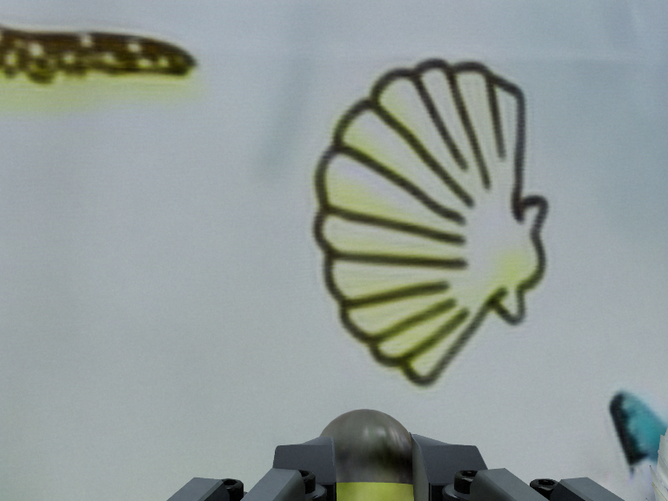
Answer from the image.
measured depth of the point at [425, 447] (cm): 19
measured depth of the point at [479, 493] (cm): 15
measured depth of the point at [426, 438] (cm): 21
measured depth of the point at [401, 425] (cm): 22
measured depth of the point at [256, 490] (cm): 14
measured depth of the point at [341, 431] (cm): 22
